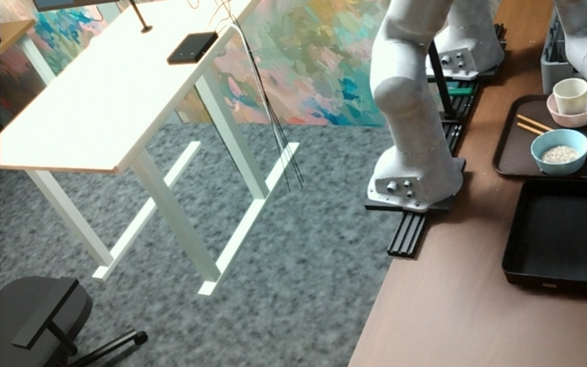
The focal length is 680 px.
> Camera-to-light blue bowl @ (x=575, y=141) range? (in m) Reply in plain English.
Close to 1.5 metres.
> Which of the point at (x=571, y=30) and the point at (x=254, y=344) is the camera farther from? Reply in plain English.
The point at (x=254, y=344) lies farther out.
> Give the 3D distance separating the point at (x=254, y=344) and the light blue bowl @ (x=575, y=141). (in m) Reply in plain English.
The distance is about 1.4 metres.
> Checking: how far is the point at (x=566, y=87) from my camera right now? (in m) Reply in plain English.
It's 1.6 metres away.
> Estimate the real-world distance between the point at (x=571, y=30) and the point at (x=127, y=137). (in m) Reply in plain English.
roughly 1.4 metres
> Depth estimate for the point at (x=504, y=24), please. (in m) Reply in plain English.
That's 2.0 metres.
